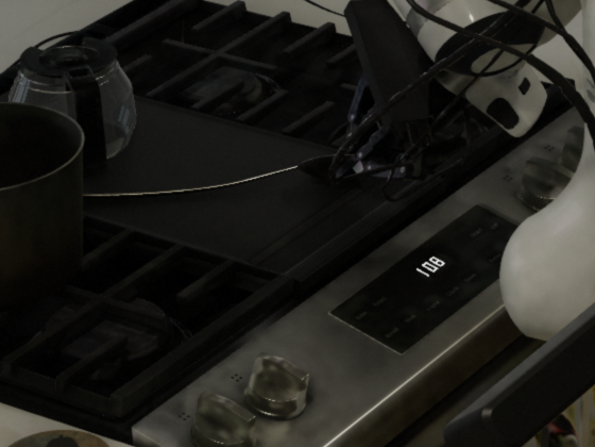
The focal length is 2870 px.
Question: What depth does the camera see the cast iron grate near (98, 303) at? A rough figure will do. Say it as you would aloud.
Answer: two hundred fifty-six centimetres

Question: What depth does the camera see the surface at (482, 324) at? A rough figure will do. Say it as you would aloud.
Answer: two hundred sixty centimetres

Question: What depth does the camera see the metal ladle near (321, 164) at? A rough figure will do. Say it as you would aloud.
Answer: two hundred seventy-two centimetres

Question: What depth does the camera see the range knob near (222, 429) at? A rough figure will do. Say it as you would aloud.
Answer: two hundred thirty-nine centimetres

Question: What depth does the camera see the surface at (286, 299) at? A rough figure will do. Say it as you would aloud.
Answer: two hundred sixty centimetres

